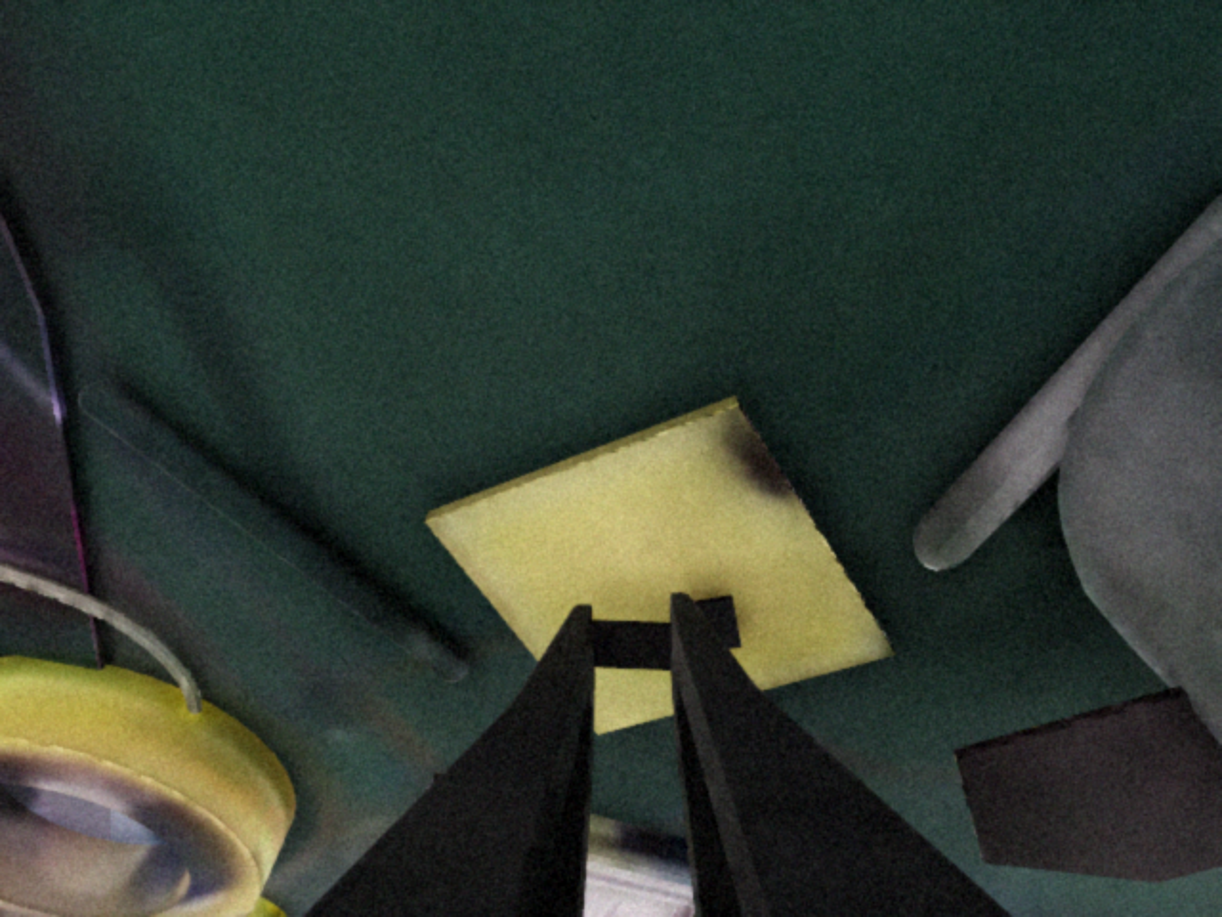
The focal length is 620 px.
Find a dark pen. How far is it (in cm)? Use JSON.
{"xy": [421, 646], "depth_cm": 13.8}
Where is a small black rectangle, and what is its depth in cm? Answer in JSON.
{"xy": [642, 637], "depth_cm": 10.9}
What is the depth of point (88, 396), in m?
0.11
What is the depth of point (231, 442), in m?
0.12
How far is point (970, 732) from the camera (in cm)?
16.4
